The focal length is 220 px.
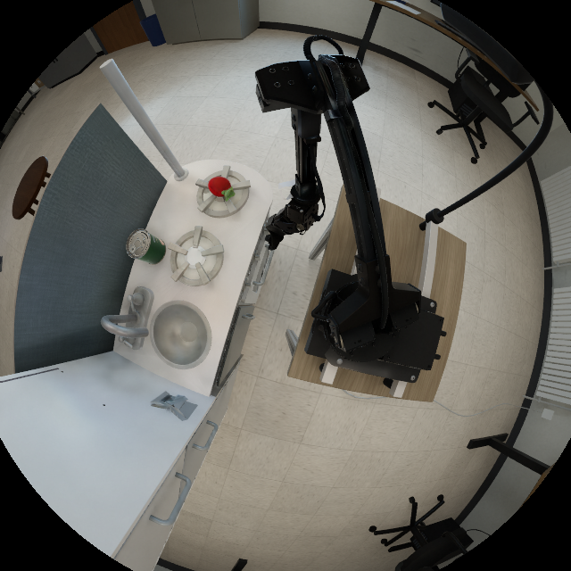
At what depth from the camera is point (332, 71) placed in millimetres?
107

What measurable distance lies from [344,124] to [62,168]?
0.41 meters

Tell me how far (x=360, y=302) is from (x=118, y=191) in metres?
0.50

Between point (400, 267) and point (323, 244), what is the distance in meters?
0.37

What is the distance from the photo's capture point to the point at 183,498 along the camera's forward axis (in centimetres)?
18.4

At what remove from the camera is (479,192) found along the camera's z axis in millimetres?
237

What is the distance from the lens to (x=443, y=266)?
417 millimetres

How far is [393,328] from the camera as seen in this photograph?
213 mm

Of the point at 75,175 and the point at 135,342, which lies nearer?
the point at 75,175

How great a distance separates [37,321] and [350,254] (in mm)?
615

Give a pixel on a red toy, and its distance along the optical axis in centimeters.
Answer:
(218, 189), 44.6 centimeters

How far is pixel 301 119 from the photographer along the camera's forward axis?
0.617 feet

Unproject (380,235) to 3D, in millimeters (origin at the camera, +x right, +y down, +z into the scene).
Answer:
(80, -42, 172)

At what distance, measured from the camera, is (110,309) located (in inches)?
17.56

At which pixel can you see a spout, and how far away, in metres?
(120, 330), 0.312 metres

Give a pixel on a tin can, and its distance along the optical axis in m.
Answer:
(152, 255), 0.432 m

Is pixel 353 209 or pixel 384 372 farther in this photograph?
pixel 384 372

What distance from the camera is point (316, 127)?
20.1 centimetres

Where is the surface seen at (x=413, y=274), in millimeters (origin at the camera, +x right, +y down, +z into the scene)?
(266, -23, 411)

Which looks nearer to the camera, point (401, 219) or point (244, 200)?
point (401, 219)
